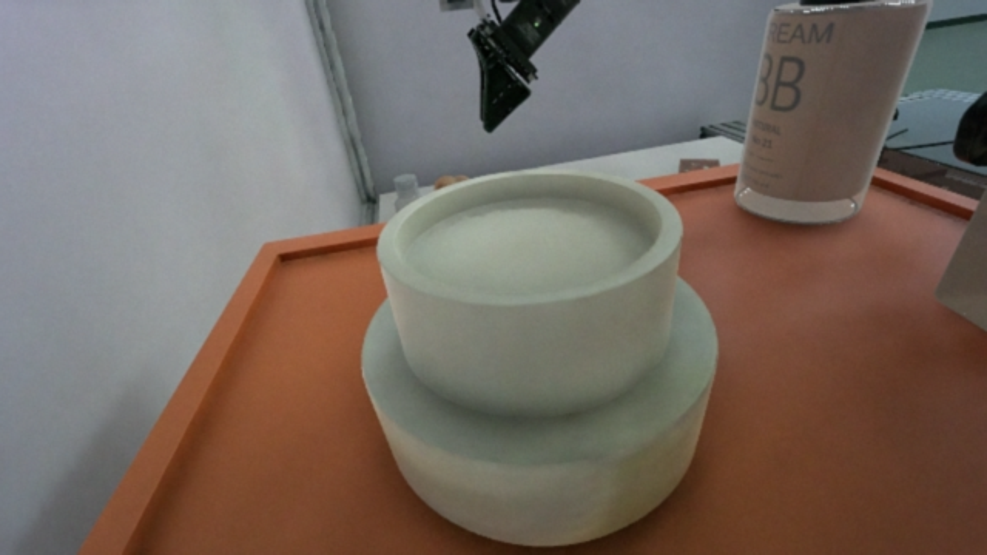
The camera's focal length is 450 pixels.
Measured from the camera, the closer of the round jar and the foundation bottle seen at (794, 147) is the round jar.
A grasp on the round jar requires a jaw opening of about 5.6 cm.
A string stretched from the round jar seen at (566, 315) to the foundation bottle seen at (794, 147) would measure 12.2 cm.
